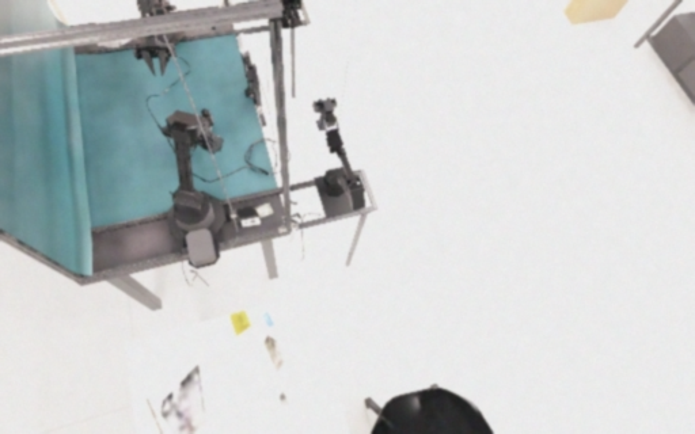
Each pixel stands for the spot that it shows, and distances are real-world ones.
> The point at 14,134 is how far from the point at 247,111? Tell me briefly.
About 2.7 feet.
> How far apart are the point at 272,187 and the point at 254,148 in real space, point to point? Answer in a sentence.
The distance is about 0.7 feet.
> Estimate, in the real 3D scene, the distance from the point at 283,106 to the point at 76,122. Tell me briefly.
Just about 4.0 feet.
